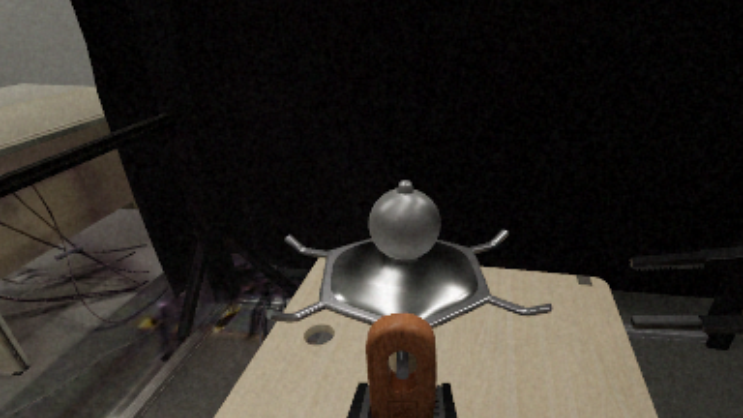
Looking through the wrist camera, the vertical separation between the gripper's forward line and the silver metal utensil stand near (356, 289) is 0.043 meters up.
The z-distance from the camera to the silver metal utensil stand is 0.180 meters.
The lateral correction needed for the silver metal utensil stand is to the left.
